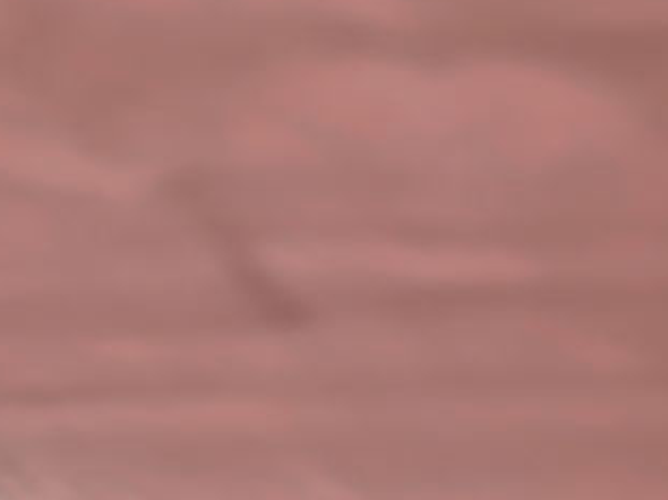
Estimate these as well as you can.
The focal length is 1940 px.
Q1. Estimate how far the spot at pixel (138, 494) lies from the spot at pixel (239, 177) in the physical scene. Round it.
A1. ~8cm

Q2. the depth at the spot at pixel (239, 177)? Round it.
A2. ~22cm

Q3. Which object, the spot at pixel (314, 417) or the spot at pixel (557, 91), has more distance to the camera?
A3. the spot at pixel (314, 417)

